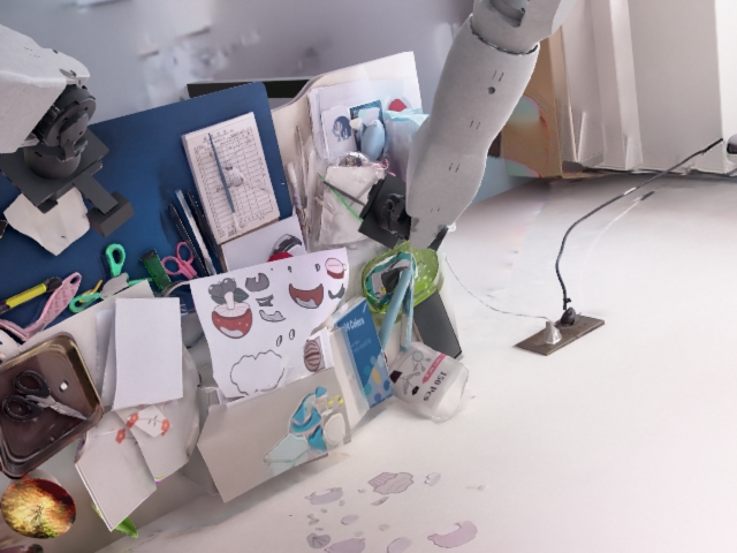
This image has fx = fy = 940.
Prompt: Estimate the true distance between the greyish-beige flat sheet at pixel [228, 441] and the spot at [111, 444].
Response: About 0.17 meters.

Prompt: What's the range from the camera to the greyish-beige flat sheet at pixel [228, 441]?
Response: About 1.40 meters.

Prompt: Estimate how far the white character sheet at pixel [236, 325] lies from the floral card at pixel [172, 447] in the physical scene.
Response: About 0.20 meters.

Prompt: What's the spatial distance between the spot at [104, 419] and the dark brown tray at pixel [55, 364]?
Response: About 0.11 meters.

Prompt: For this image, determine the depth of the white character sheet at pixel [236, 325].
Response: About 1.42 meters.

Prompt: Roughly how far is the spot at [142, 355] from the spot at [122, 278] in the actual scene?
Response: About 0.12 meters.

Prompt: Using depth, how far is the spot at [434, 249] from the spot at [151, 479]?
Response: About 0.55 meters.

